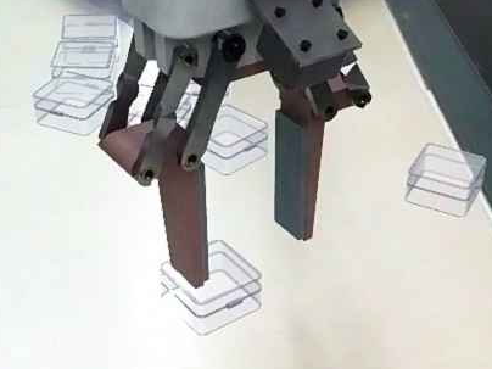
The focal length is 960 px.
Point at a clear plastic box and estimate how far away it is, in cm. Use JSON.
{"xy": [439, 169], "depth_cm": 54.2}
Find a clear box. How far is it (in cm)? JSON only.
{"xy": [87, 111], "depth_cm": 57.7}
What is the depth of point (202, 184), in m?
0.381
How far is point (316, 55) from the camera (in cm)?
32.4
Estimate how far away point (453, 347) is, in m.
0.455
